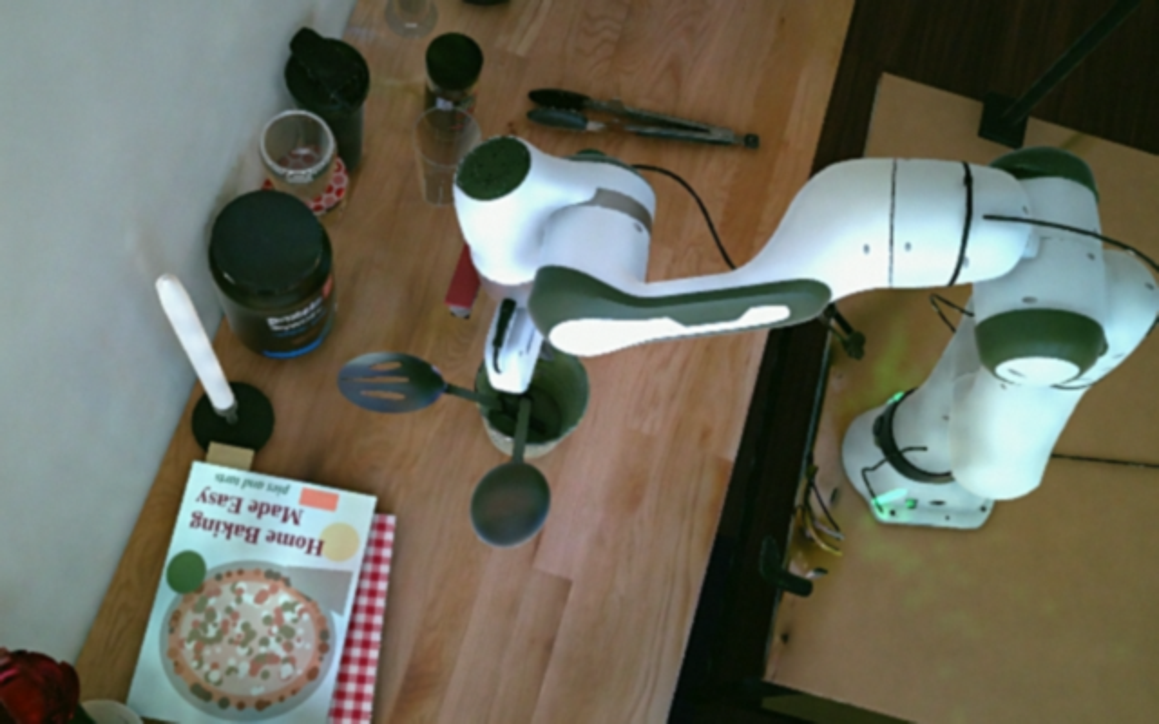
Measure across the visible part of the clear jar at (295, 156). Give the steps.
Physical span ~ 8.3 cm
Edges: (259, 156), (336, 156)
Apparent span = 336 - 259 = 77 px
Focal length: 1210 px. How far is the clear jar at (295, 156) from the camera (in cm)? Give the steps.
Distance = focal length * physical span / apparent span = 1210 * 8.3 / 77 = 130.4 cm
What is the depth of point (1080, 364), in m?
1.026
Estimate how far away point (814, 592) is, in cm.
162.4
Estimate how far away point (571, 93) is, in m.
1.586
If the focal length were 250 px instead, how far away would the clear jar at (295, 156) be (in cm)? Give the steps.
Distance = focal length * physical span / apparent span = 250 * 8.3 / 77 = 26.9 cm
